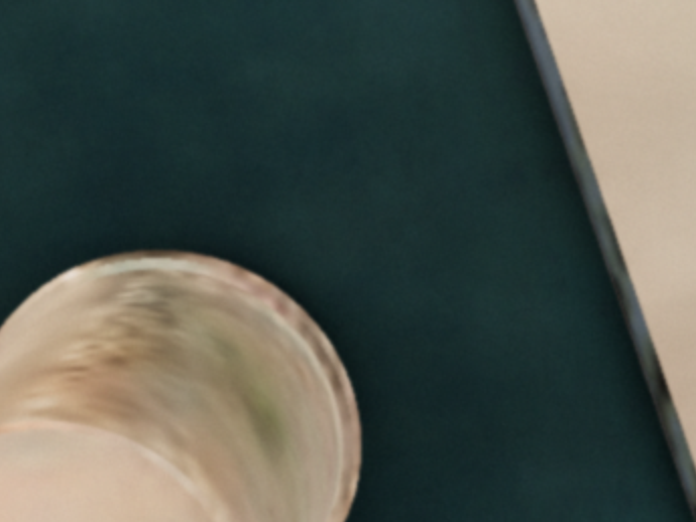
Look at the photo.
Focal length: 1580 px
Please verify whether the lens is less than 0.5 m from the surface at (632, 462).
Yes.

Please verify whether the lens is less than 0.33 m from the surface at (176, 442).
Yes.

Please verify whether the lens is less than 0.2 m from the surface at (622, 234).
No.

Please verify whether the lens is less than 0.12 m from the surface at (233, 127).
No.

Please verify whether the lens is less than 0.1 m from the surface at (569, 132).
No.

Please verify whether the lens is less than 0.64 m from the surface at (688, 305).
Yes.

